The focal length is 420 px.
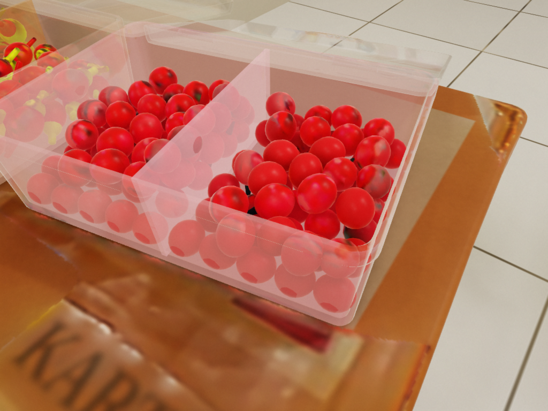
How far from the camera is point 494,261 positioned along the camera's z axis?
1.873 feet

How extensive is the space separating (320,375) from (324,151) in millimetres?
73

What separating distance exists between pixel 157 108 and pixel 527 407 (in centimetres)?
47.8

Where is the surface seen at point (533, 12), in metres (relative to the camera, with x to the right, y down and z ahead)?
(0.716, -0.533, 1.171)

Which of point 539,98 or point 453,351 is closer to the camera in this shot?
point 453,351

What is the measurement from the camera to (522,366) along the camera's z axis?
0.469 metres

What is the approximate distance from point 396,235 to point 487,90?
34.35 inches

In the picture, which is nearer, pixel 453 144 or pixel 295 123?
pixel 295 123

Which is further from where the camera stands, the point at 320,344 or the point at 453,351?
the point at 453,351

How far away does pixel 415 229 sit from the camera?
0.152 metres

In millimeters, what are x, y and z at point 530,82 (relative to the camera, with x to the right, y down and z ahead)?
(547, -262, 903)

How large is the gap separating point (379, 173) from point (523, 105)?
85.9 cm

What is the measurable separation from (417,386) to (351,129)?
8.8 centimetres

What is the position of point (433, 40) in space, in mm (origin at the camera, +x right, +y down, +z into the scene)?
(398, -410, 1057)

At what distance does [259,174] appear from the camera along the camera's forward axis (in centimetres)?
14.1

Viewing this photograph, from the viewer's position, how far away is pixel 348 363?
0.387 ft

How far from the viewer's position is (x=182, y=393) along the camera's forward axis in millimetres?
113

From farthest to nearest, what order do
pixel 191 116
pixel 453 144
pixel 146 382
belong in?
pixel 453 144, pixel 191 116, pixel 146 382

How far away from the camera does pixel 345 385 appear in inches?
4.47

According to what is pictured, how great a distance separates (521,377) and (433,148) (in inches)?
15.76

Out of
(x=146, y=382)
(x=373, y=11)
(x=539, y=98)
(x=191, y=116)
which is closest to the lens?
(x=146, y=382)

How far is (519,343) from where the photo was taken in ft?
1.602

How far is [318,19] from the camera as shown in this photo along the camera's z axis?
45.98 inches
